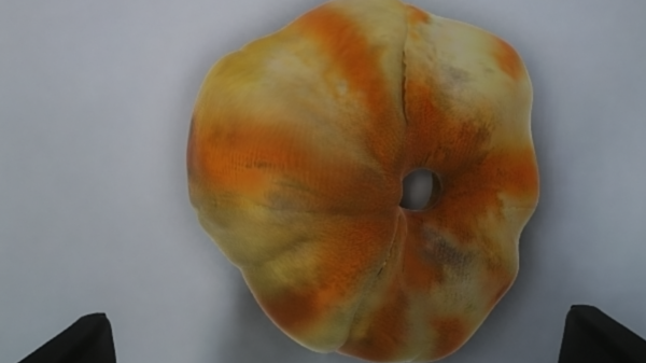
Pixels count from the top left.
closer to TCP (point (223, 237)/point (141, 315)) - Point (223, 237).
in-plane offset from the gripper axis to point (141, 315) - 2.4 inches to the left, 1.5 inches down.
